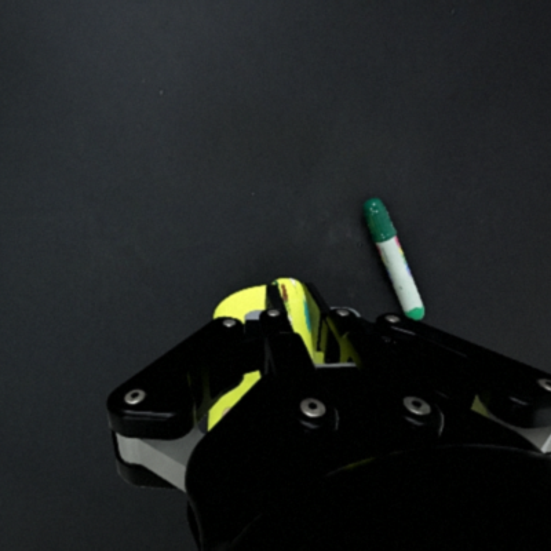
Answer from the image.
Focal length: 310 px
Question: How much should the end effector move right or left, up or down, and forward or back to get to the green marker near column 413, row 306? In cm, please.
Answer: right: 12.7, down: 4.6, forward: 8.2

